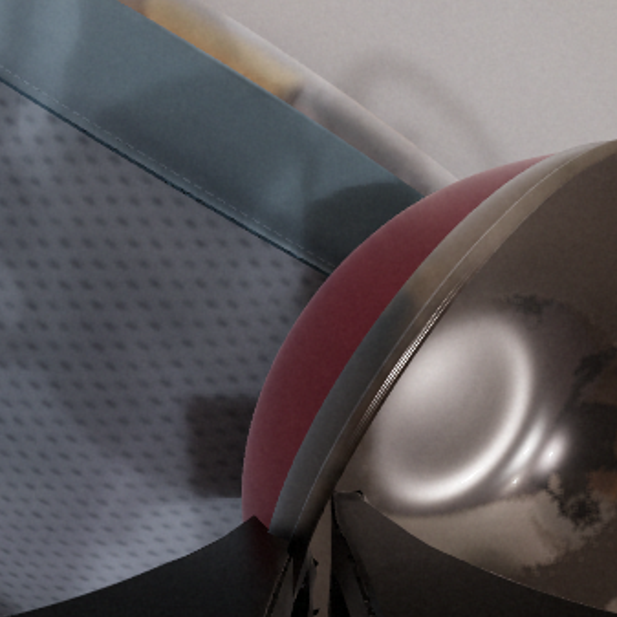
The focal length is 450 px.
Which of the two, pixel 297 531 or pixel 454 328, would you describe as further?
pixel 454 328

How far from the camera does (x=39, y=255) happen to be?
106mm

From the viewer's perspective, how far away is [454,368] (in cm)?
10.9

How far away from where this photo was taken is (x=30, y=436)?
0.111 meters

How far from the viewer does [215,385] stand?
0.415 ft

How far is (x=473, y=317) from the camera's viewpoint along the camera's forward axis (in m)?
0.107

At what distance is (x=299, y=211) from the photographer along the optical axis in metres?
0.125

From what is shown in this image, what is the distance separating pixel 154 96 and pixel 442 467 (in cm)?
12.7

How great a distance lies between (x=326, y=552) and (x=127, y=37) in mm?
138

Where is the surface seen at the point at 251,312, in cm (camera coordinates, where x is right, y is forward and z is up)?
(-1.6, 12.7, -0.1)

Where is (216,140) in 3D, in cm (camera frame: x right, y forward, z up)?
(-2.5, 11.4, 4.5)

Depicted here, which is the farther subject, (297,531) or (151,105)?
(151,105)

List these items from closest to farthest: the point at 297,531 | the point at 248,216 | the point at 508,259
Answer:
the point at 297,531
the point at 508,259
the point at 248,216

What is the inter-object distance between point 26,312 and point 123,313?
2.8 centimetres

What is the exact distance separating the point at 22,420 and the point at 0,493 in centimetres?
2.9

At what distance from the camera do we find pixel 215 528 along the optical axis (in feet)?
0.438

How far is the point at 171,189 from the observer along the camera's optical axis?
114 mm

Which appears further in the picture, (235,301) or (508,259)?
(235,301)

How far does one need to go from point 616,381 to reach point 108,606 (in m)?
0.130

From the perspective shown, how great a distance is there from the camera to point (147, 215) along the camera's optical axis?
113 millimetres

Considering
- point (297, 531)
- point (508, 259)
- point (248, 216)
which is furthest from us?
point (248, 216)

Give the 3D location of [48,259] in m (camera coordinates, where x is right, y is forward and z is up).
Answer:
(-0.070, 0.107, 0.010)

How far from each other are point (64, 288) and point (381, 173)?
0.324ft
